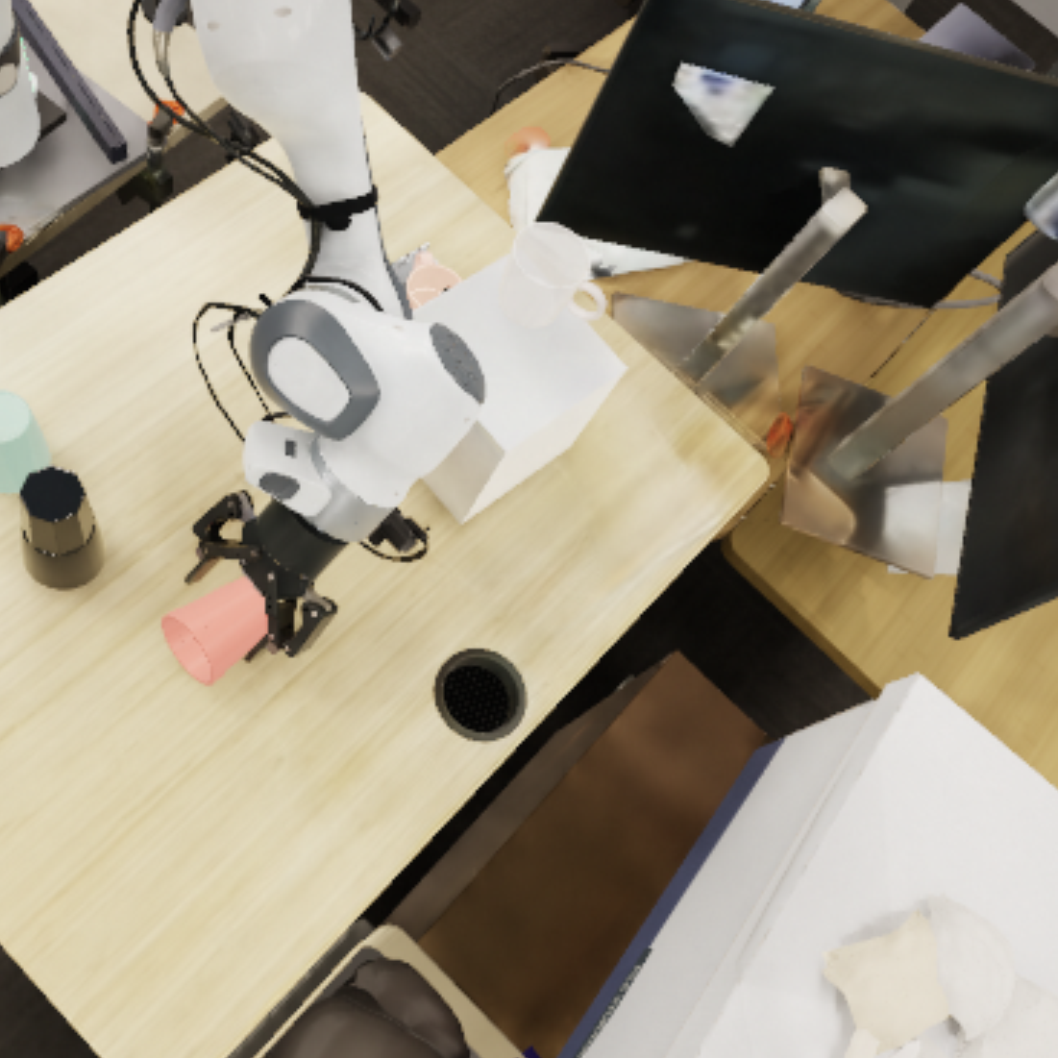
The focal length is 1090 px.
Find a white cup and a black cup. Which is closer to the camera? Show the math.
White cup: at (560, 269), depth ≈ 102.7 cm
Black cup: at (56, 500), depth ≈ 90.9 cm
Compare the depths: 90.9 < 102.7
Answer: black cup
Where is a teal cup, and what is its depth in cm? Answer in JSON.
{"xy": [1, 451], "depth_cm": 97.7}
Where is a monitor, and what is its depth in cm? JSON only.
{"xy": [739, 183], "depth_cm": 116.9}
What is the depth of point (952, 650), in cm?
139.5
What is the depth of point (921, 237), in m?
1.223
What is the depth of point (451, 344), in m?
0.827
